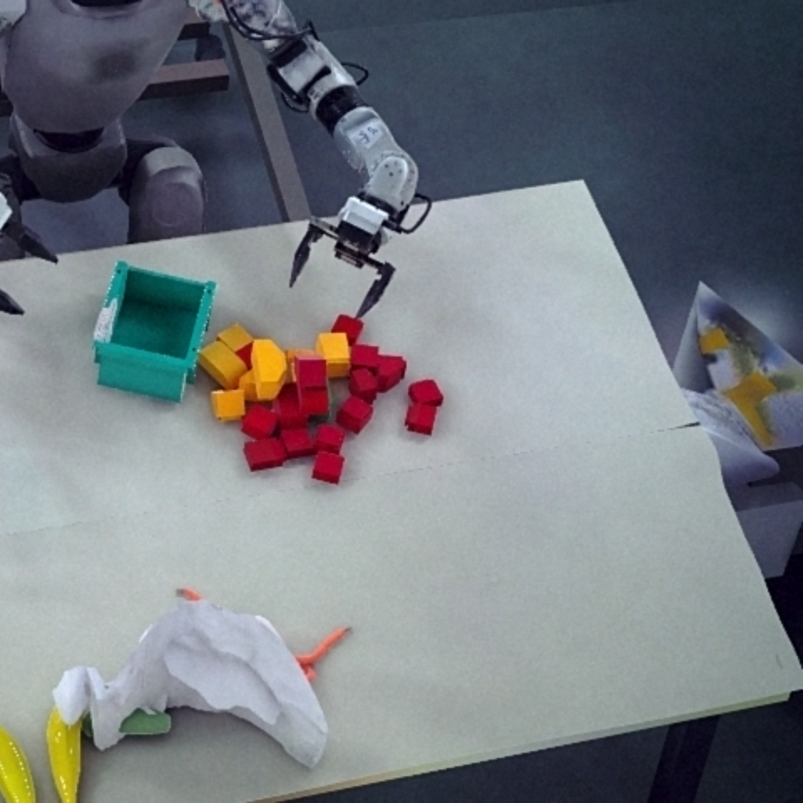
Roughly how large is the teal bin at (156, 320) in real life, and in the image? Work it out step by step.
Actual size ≈ 12.1 cm
Opposite edges: (99, 318), (200, 344)
Size in pixels = √((200 − 99)² + (344 − 318)²) = 104 px
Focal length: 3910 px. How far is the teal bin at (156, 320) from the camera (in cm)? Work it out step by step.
Distance = focal length × actual size ÷ size in pixels = 3910 × 12.1 ÷ 104 = 454.9 cm
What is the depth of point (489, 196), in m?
4.803
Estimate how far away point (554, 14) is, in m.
6.138
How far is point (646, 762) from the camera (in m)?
5.246
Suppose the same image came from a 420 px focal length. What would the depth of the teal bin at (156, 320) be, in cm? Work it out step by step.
Distance = focal length × actual size ÷ size in pixels = 420 × 12.1 ÷ 104 = 48.9 cm
